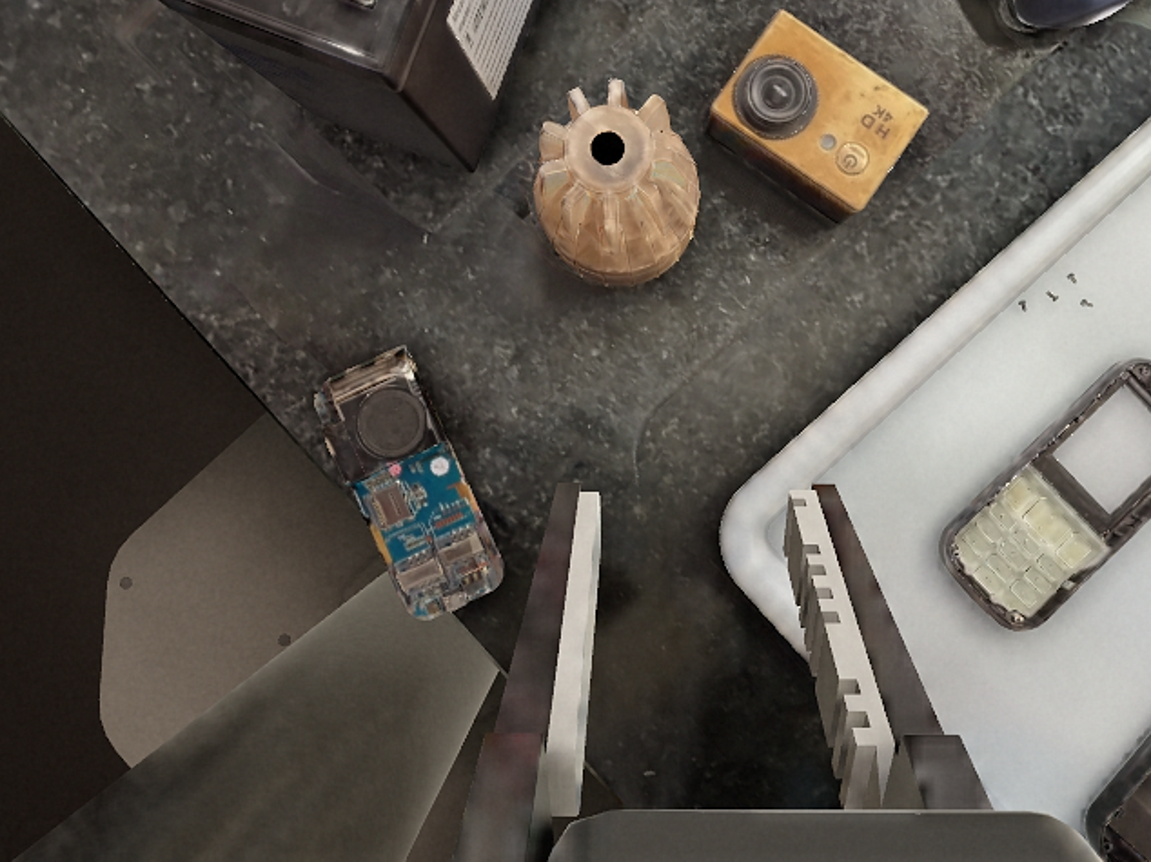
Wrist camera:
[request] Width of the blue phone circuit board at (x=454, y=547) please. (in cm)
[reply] 3.8 cm
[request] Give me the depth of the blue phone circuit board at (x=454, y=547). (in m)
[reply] 0.259 m
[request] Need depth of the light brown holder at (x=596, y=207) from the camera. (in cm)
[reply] 20.4 cm
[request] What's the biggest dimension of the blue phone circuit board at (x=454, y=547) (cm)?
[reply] 9.1 cm
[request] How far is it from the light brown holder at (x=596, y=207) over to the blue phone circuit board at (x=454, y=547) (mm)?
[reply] 132 mm
